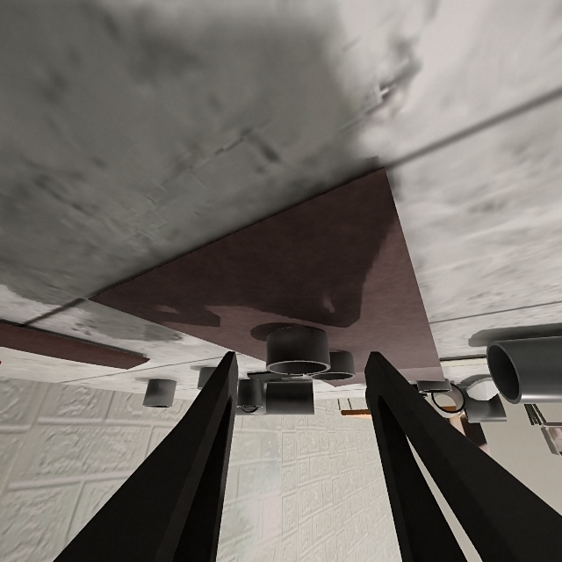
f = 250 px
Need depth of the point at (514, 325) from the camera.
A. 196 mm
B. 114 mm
B.
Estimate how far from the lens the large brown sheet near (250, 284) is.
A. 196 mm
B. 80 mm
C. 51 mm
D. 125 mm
B.
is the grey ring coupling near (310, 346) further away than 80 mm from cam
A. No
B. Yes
B.
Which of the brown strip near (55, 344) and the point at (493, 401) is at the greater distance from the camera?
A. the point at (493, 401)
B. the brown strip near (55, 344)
A.
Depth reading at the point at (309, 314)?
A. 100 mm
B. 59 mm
A.
